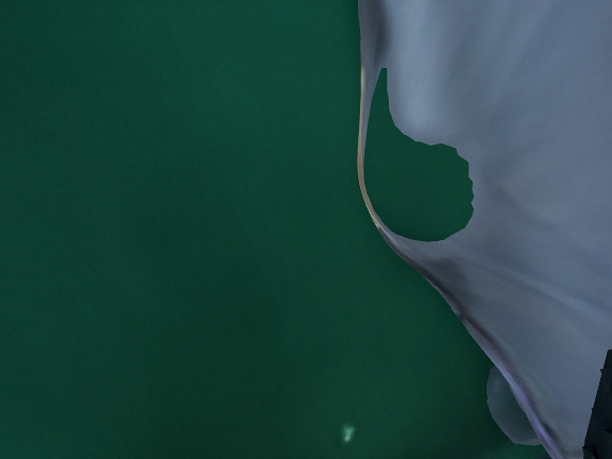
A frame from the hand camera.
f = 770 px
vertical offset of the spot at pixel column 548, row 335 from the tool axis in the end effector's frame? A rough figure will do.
down: 2 inches
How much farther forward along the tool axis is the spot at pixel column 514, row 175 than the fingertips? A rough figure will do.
5 inches
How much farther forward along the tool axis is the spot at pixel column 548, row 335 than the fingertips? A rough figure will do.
4 inches
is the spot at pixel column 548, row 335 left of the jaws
no
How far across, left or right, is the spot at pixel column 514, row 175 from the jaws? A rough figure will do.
right: 3 inches
